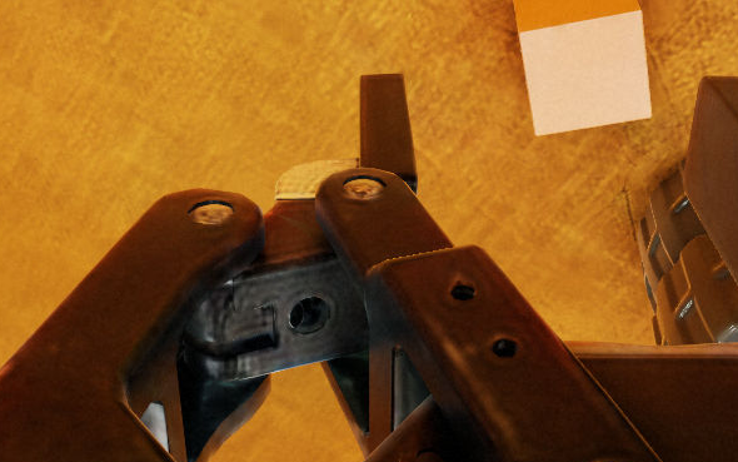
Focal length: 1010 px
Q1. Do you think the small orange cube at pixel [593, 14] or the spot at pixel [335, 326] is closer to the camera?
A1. the spot at pixel [335, 326]

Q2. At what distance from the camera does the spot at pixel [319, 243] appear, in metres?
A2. 0.123 metres

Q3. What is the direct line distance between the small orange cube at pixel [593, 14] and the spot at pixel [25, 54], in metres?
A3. 0.138 metres

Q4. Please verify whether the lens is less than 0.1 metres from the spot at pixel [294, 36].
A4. no

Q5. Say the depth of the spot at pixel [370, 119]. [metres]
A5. 0.147 metres

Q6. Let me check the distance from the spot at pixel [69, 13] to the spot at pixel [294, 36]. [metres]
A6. 0.055 metres

